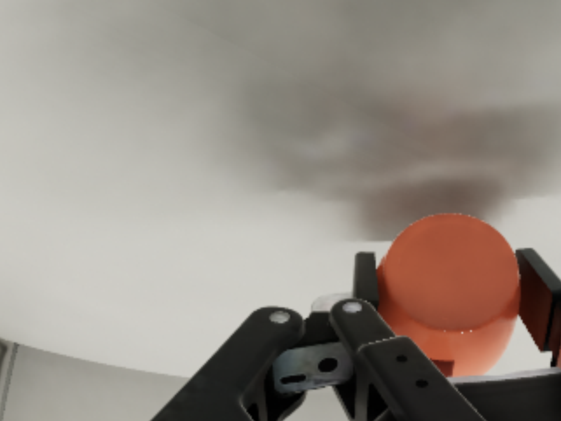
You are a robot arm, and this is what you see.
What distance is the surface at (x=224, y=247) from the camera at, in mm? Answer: Somewhere near 228 mm.
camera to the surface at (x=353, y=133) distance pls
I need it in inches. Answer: Roughly 5.6 in from the viewpoint.
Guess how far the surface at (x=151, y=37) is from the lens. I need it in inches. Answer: It's about 4.6 in away.
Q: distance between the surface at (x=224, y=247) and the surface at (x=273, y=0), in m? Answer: ~0.144 m
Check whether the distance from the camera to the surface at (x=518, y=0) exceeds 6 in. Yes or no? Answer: No
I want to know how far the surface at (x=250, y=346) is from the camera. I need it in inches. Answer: The depth is 4.1 in.
